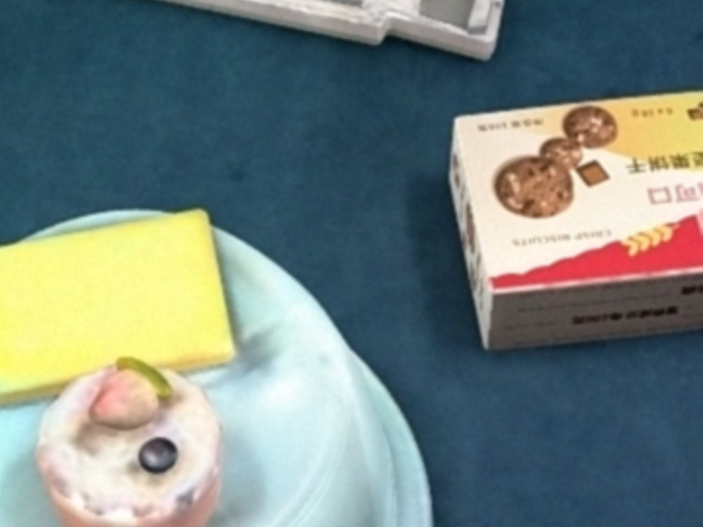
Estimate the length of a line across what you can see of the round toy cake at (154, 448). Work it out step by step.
True span ~ 6.9 cm
Edges: (50, 501), (218, 417)
Span in pixels = sqrt((218 - 50)**2 + (501 - 417)**2) = 188 px
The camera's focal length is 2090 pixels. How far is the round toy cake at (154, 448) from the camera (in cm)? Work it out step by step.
Depth = focal length * true span / span in pixels = 2090 * 6.9 / 188 = 76.7 cm
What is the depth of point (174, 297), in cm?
83.6
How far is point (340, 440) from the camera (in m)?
0.81
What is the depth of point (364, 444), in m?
0.83
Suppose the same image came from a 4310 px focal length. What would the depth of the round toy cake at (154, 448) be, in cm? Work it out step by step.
Depth = focal length * true span / span in pixels = 4310 * 6.9 / 188 = 158.2 cm
